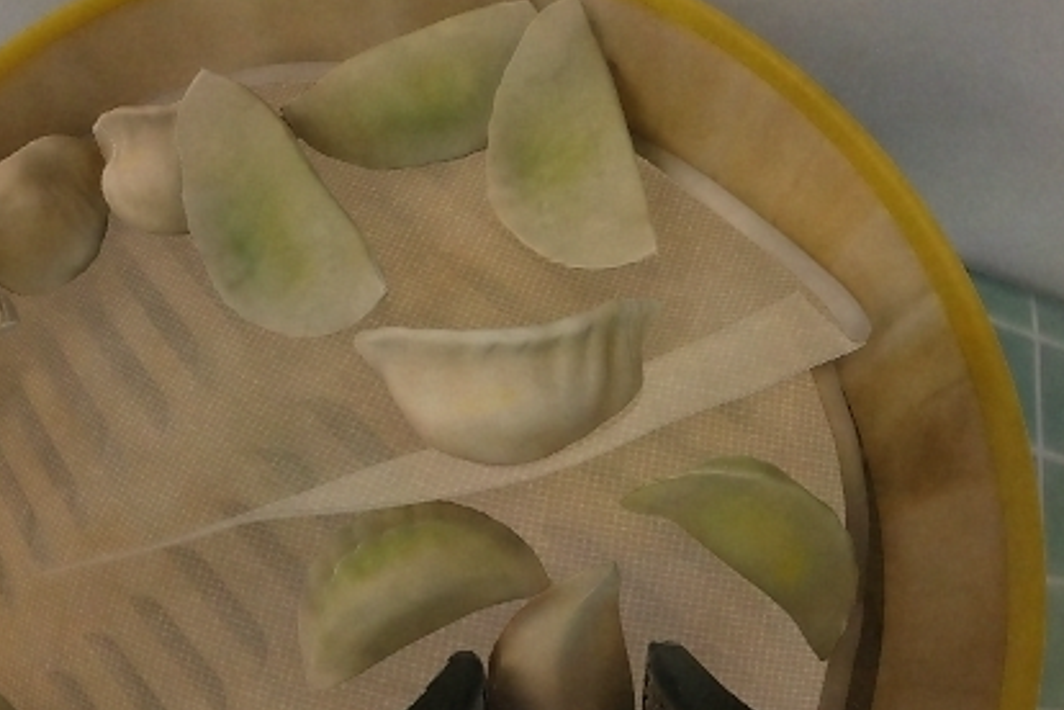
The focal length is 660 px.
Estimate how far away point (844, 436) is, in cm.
12.5
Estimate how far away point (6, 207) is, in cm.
11.0
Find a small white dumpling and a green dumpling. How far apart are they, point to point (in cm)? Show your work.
Small white dumpling: pixel (42, 230), depth ≈ 12.0 cm
Green dumpling: pixel (540, 104), depth ≈ 13.4 cm
Gap across the image ≈ 11.8 cm
Depth gap = 13.4 − 12.0 = 1.4 cm
Straight-line distance = √(gap across the image² + depth gap²) = √(11.8² + 1.4²) = 11.9 cm
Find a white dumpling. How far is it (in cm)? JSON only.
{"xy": [499, 379], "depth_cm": 10.4}
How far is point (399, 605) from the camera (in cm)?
9.7
